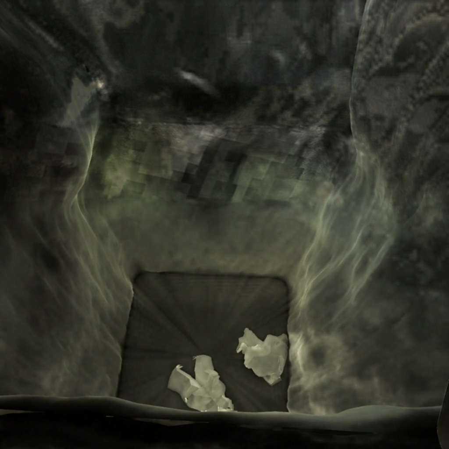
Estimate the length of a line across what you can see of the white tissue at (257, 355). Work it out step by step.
True size ≈ 7.3 cm
Edge pixels: (236, 351), (285, 361)
Size in pixels = √((285 − 236)² + (361 − 351)²) = 50 px
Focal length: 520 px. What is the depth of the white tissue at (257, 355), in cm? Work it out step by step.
Depth = focal length × true size ÷ size in pixels = 520 × 7.3 ÷ 50 = 75.9 cm
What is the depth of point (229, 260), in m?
0.744
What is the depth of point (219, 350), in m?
0.738
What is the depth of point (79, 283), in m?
0.563
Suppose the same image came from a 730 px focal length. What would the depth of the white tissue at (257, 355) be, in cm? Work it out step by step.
Depth = focal length × true size ÷ size in pixels = 730 × 7.3 ÷ 50 = 106.6 cm
